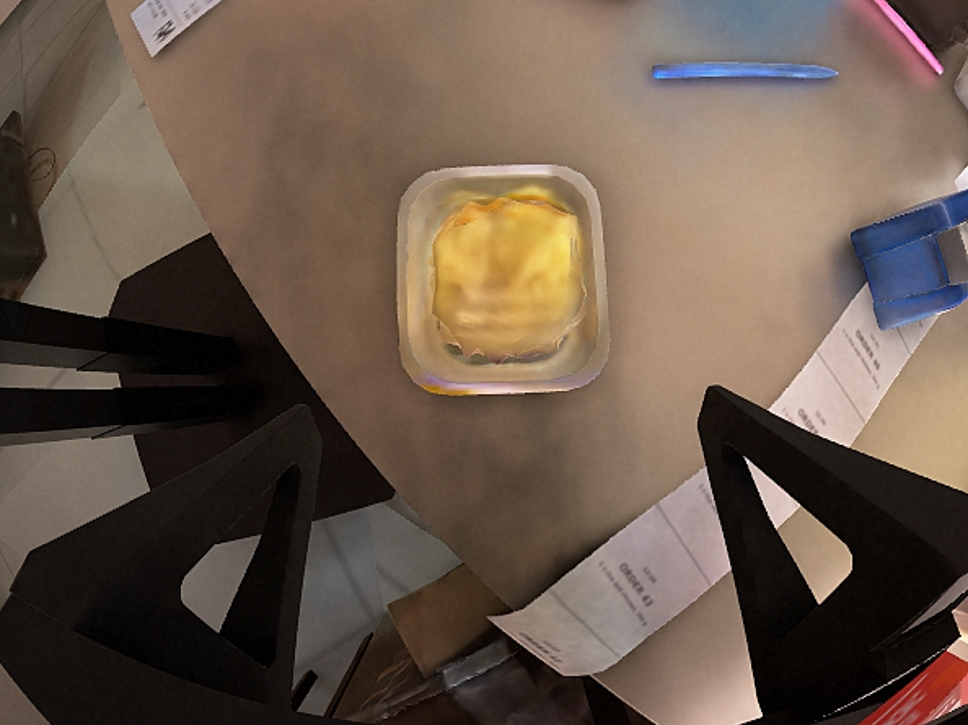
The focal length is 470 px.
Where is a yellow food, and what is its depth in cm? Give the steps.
Location: (519, 276)
Edges: (495, 200), (516, 358)
Size in pixels = √((516 − 495)² + (358 − 200)²) = 159 px
Physical size ≈ 6.5 cm
Distance from the camera = focal length × physical size / size in pixels = 470 × 6.5 / 159 = 19.2 cm
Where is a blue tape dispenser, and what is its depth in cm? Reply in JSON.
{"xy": [936, 238], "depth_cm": 16.3}
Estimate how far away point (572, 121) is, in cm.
22.4
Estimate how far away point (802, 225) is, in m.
0.218
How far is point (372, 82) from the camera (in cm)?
22.6
